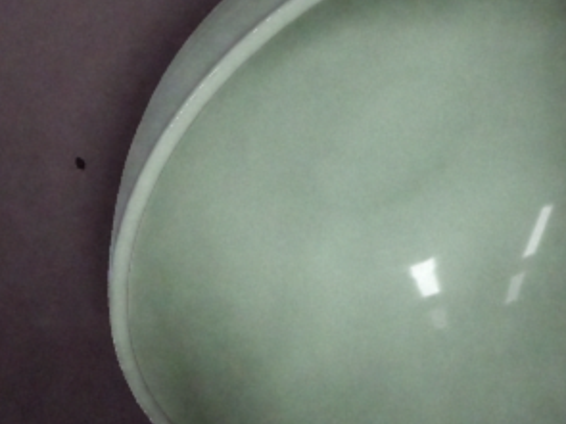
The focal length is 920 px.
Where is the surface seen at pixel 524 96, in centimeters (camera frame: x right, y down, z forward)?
(5.5, -2.6, 21.8)

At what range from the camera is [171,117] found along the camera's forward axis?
0.454ft

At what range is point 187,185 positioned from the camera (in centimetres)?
19.9

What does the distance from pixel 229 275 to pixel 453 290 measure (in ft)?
0.192

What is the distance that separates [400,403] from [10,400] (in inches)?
3.97

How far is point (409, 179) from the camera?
0.227m

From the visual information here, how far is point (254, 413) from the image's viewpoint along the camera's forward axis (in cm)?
20.7

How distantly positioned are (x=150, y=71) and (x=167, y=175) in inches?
0.93

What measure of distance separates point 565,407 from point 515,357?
0.052ft

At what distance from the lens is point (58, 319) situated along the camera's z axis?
22.9cm

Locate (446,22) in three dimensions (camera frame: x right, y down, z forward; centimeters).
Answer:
(3.5, -4.1, 20.4)

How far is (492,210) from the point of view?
0.233m

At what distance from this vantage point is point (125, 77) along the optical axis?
0.640 feet

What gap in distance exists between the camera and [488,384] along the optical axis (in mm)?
228
